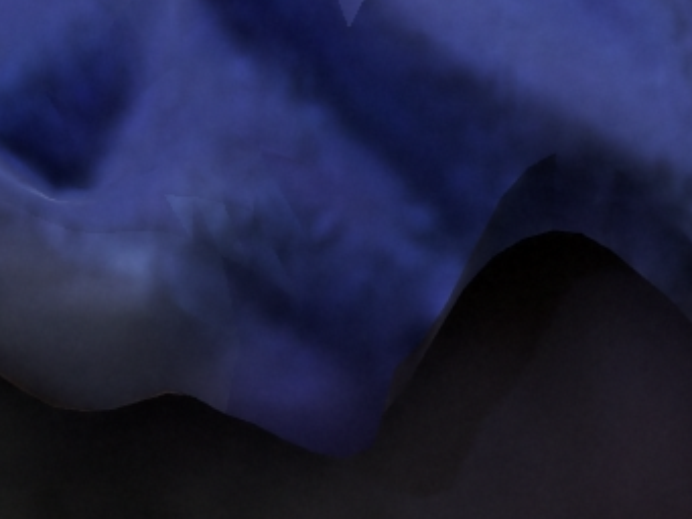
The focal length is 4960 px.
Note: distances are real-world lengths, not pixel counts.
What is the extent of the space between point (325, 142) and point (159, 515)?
6.4 cm

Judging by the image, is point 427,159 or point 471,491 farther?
point 471,491

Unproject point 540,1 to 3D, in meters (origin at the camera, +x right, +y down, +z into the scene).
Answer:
(0.027, -0.036, 0.682)

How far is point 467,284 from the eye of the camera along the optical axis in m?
0.712

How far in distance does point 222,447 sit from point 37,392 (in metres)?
0.042

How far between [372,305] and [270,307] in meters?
0.016

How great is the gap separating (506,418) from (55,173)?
86 millimetres

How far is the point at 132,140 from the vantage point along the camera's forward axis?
0.681 m

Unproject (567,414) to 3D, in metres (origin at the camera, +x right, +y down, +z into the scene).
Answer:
(0.032, 0.023, 0.727)

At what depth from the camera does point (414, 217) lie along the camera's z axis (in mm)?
685

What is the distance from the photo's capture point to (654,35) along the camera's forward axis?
0.683 m

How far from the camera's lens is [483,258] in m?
0.692

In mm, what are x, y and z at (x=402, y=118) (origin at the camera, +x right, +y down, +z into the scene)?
(8, -19, 683)

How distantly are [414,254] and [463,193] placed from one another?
0.43 inches

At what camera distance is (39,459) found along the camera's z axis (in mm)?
700

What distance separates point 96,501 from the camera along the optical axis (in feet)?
2.317

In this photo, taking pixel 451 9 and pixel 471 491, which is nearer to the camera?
pixel 451 9

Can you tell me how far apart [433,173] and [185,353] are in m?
0.043

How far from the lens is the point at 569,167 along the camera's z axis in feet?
2.246

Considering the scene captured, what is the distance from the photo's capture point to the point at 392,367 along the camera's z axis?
0.689 metres
